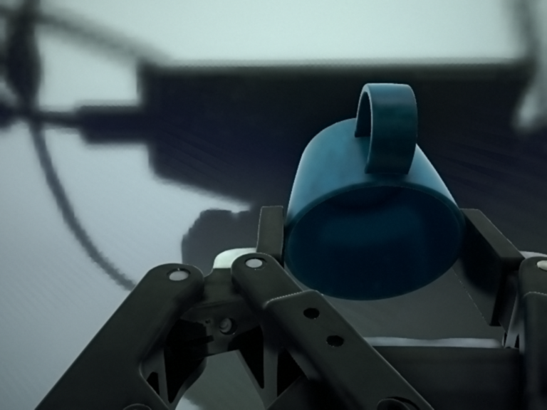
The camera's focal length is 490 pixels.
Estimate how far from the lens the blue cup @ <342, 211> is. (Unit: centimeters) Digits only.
19.9
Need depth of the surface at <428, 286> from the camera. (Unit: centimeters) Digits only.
24.8
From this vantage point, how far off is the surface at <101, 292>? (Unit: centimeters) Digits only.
24.9
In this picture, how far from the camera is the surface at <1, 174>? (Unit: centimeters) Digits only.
21.2
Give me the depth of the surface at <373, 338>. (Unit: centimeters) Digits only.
10.0
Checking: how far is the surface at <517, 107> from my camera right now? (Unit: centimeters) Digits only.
19.6
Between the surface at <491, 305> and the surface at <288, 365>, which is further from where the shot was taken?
surface at <491, 305>
